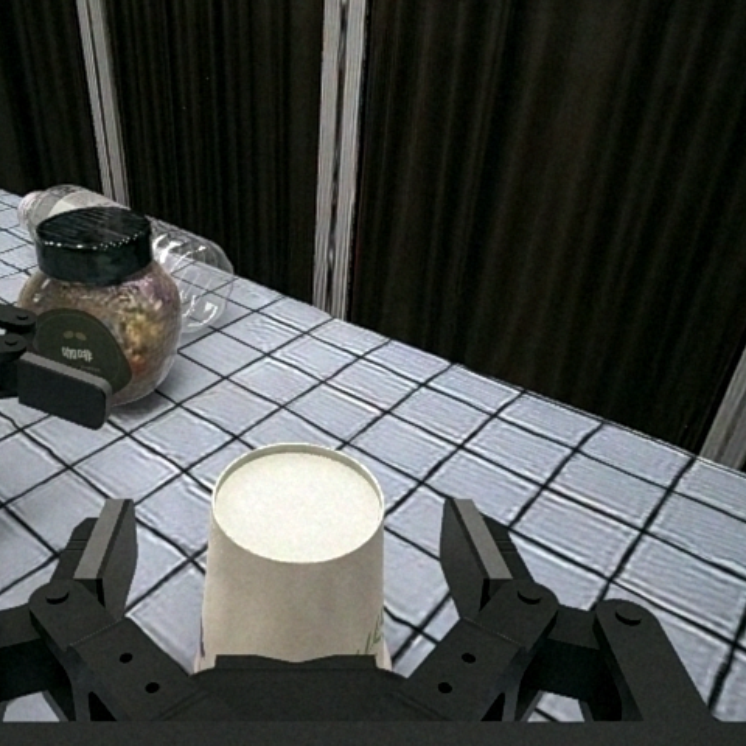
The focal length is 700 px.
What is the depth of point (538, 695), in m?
0.150
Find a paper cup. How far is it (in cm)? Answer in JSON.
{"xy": [283, 532], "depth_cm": 20.5}
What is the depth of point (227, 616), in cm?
21.1
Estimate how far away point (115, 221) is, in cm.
38.4
